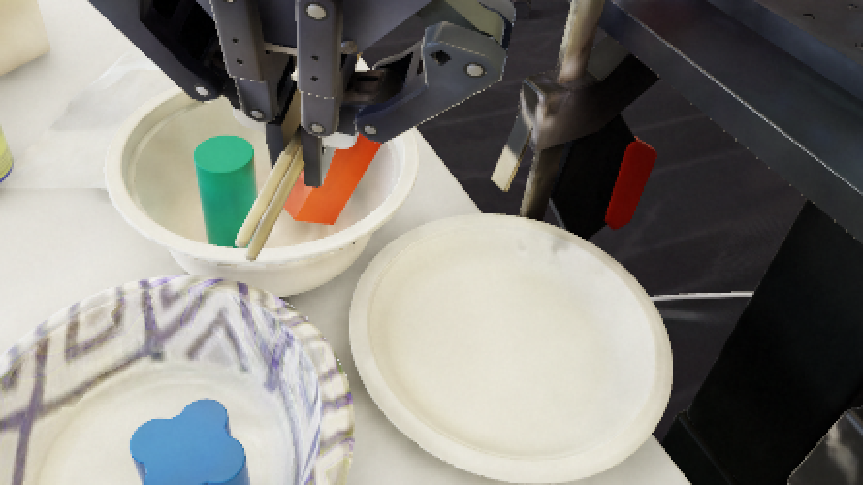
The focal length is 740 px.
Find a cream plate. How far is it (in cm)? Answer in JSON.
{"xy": [565, 354], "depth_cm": 35.4}
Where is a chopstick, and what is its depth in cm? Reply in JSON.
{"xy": [295, 173], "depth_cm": 26.3}
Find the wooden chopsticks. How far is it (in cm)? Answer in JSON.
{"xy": [272, 181], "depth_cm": 25.2}
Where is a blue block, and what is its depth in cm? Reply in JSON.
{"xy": [175, 480], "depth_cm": 25.7}
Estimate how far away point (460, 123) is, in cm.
175.5
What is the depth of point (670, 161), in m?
1.681
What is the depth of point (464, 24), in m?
0.203
